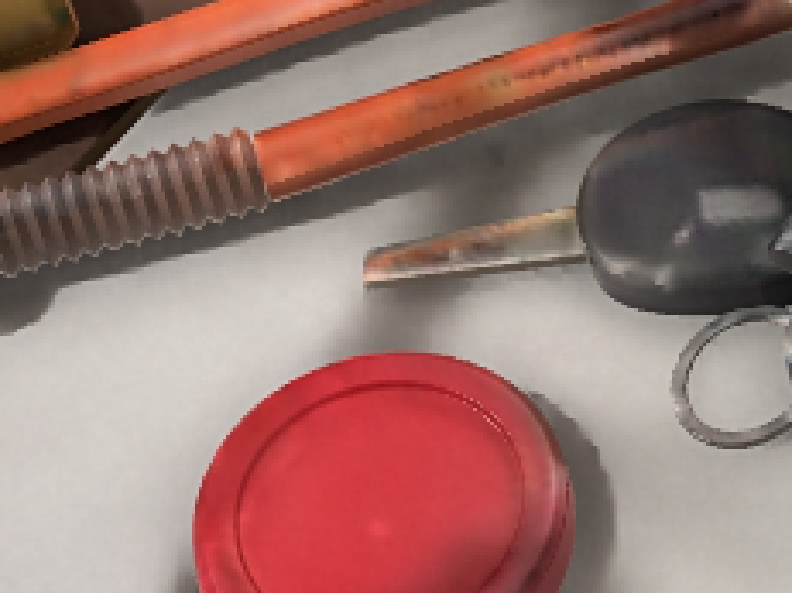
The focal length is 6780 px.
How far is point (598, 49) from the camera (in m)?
1.246
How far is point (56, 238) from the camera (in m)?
1.236
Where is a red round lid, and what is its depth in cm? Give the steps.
Pixel: (406, 509)
Opposite edges: (199, 579), (571, 486)
Span in the image = √((571 - 199)² + (579 - 486)²) = 383 px
Physical span ≈ 6.8 cm
Depth = focal length × physical span / span in the image = 6780 × 6.8 / 383 = 120.4 cm
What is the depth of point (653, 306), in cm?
124.2
